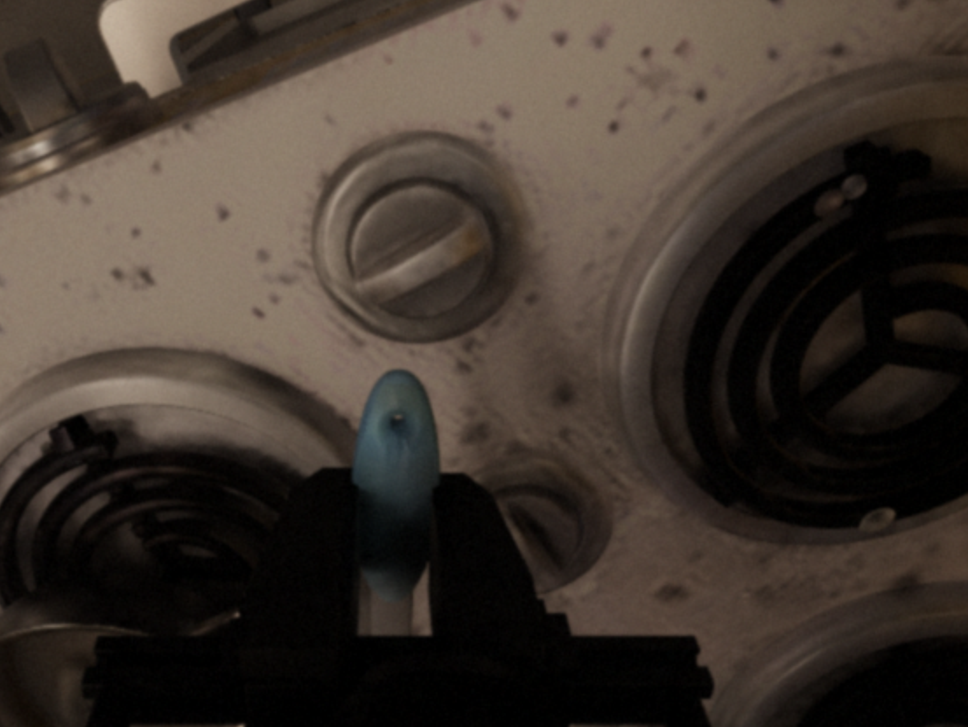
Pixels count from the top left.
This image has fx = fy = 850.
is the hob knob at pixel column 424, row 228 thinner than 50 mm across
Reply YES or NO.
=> YES
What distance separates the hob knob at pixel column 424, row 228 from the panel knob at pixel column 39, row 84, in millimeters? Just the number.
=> 115
